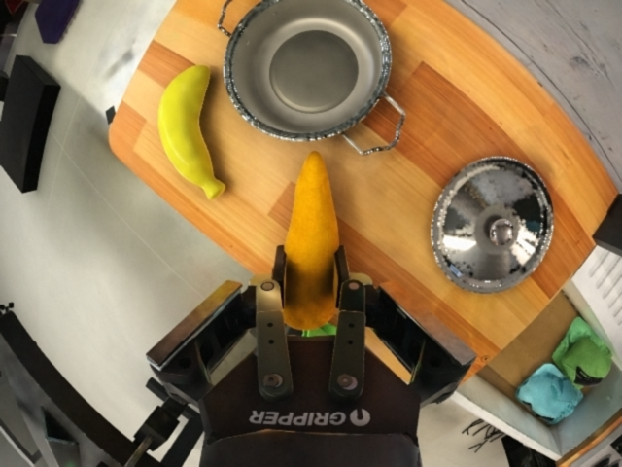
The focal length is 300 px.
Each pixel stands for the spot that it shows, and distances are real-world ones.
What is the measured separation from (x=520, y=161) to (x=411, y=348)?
0.141 metres

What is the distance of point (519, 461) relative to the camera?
0.778 meters

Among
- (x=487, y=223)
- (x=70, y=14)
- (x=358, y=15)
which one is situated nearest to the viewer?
(x=358, y=15)

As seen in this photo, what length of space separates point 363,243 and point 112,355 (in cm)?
160.2

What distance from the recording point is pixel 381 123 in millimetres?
177

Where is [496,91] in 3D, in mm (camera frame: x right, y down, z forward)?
(123, -94, 154)

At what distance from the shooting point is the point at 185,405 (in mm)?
200

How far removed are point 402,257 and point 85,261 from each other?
1388mm

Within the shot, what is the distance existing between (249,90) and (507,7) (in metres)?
0.172

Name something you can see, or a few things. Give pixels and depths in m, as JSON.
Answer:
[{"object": "green cloth", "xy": [582, 349], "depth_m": 0.241}, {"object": "yellow banana", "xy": [186, 138], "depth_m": 0.175}, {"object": "silver pot lid", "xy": [507, 199], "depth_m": 0.169}, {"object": "black case", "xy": [17, 115], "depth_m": 0.841}, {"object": "light blue cloth", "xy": [553, 385], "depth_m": 0.266}]

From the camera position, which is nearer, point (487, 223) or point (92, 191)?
point (487, 223)

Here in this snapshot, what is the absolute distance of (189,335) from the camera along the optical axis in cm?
11.1

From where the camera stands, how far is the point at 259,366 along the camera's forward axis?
10.0cm

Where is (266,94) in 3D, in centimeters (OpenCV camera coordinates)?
(-3.0, -9.4, 18.5)

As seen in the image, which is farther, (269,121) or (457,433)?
(457,433)

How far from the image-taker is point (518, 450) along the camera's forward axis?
78.8 cm

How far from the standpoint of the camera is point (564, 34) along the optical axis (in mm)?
89

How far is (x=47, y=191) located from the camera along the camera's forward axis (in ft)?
3.348
